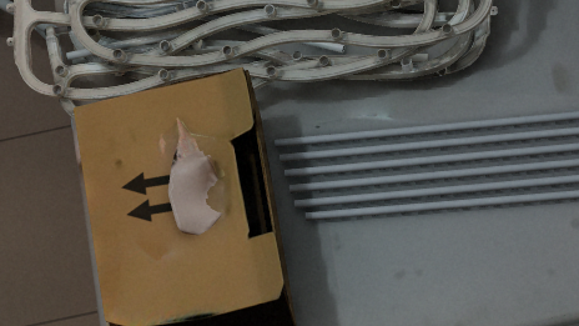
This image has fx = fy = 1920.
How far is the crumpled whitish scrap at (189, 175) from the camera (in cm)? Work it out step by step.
Actual size ~ 5.9 cm
Edge pixels: (169, 178), (216, 173)
Size in the image = sqrt((216 - 169)**2 + (178 - 173)**2) = 47 px
Depth = focal length * actual size / size in the image = 1920 * 5.9 / 47 = 241.0 cm
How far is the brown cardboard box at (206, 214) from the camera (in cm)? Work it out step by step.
Actual size ~ 23.4 cm
Edge pixels: (92, 234), (275, 203)
Size in the image = sqrt((275 - 92)**2 + (234 - 203)**2) = 186 px
Depth = focal length * actual size / size in the image = 1920 * 23.4 / 186 = 241.5 cm
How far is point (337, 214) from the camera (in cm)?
253.0
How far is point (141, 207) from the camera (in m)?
2.415
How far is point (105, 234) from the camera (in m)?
2.409
